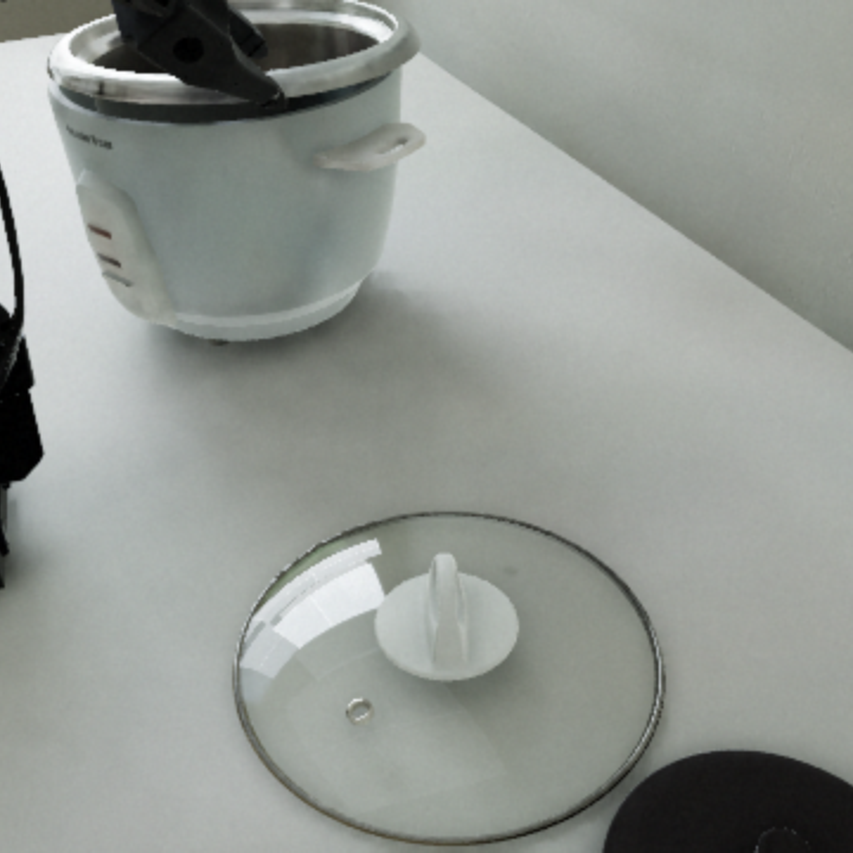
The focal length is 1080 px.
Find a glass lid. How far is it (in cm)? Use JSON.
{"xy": [522, 614], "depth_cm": 48.9}
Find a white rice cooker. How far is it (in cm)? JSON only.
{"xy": [212, 200], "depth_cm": 61.1}
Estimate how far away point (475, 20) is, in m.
1.166
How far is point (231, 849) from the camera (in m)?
0.420
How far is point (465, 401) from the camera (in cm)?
65.9
